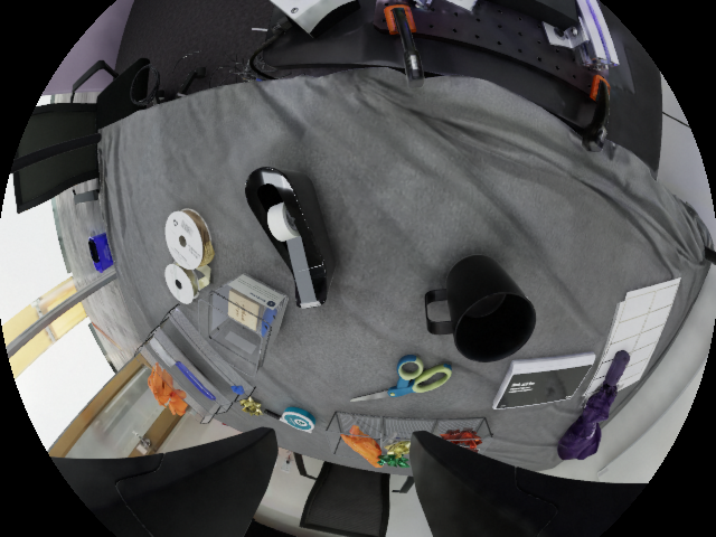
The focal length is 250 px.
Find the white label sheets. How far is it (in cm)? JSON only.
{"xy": [629, 337], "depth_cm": 26.4}
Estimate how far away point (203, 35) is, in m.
0.719
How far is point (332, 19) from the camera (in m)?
0.177
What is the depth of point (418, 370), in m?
0.356
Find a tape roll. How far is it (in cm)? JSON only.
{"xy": [285, 227], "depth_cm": 23.9}
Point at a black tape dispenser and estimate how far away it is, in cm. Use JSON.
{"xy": [300, 192], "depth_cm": 24.0}
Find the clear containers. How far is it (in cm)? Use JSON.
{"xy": [195, 350], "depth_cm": 46.8}
